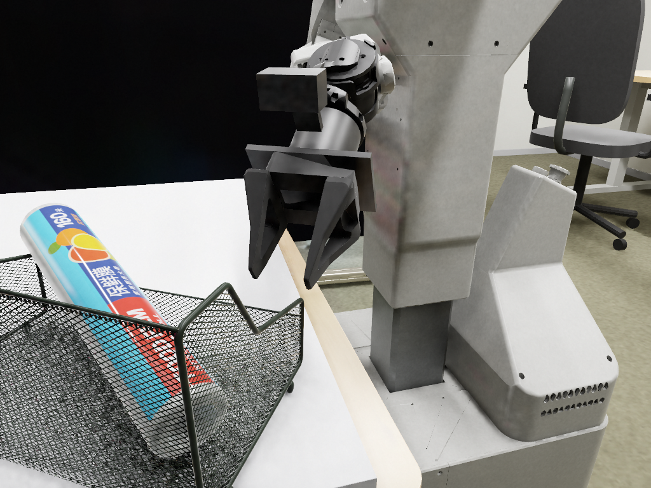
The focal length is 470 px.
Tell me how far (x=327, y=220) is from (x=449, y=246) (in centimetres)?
51.2

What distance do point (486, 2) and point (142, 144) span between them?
137.9cm

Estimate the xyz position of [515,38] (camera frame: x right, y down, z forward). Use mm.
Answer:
(275, -298, 679)

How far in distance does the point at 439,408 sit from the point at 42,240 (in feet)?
2.391

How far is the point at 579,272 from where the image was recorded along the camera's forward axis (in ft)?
6.449

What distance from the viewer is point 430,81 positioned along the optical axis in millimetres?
669

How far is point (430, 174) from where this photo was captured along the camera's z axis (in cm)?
72.8

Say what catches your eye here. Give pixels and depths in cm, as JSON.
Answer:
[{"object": "black wire mesh basket", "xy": [198, 310], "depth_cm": 23.9}]

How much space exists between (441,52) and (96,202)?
2.157 ft

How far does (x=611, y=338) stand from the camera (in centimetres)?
153.0

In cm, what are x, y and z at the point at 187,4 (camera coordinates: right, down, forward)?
(-45.1, -78.6, 153.3)

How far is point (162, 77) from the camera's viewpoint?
5.328 feet

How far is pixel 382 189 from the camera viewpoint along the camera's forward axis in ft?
2.652

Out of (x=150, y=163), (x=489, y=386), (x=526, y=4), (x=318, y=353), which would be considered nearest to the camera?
(x=318, y=353)

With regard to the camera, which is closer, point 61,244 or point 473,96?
point 61,244

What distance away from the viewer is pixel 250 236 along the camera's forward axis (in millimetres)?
342

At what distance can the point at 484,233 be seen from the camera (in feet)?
3.083

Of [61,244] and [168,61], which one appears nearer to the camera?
[61,244]
